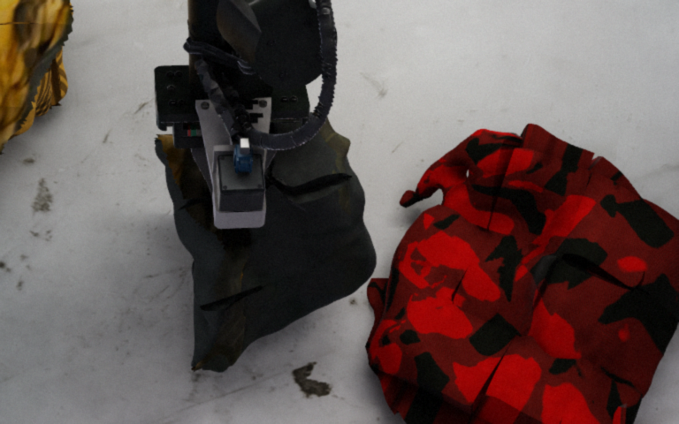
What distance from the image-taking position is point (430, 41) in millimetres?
1524

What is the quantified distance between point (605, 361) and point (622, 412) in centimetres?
4.3

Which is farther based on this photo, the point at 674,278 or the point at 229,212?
the point at 674,278

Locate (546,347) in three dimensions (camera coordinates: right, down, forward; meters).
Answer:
(0.153, 0.100, 1.367)

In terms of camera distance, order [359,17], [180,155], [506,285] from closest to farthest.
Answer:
1. [180,155]
2. [506,285]
3. [359,17]

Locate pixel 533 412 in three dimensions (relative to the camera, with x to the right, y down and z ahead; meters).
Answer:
(0.142, 0.147, 1.358)

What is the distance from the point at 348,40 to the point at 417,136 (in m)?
0.098

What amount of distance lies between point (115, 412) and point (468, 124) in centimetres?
36.8

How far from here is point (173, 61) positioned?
4.912 feet

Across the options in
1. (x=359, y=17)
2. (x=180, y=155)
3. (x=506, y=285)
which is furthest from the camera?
(x=359, y=17)

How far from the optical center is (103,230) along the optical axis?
4.783 ft

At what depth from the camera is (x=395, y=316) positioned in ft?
4.645

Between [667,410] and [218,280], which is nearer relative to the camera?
[218,280]

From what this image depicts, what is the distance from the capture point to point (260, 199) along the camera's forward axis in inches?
46.39

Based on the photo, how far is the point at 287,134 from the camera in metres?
1.134

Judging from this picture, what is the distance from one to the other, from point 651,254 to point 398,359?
0.207 meters

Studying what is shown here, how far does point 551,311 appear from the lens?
4.470 ft

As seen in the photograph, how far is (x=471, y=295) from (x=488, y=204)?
0.236 ft

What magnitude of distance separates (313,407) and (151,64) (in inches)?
12.07

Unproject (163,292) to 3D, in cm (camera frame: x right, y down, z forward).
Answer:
(-13.8, 6.3, 145.1)

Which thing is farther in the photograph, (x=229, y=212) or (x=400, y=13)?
(x=400, y=13)

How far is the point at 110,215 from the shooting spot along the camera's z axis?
1.461 meters

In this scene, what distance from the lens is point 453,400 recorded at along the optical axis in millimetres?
1378
